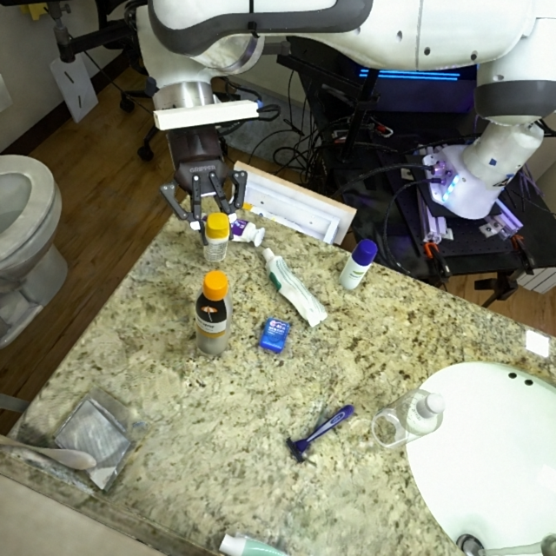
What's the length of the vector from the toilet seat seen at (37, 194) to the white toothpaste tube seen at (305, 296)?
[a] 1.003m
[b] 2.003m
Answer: [a]
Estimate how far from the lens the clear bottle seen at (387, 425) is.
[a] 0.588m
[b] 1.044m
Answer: [a]
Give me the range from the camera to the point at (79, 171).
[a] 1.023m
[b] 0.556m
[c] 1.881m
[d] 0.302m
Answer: [c]
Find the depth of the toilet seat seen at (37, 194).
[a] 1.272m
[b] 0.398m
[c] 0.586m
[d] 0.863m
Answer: [a]
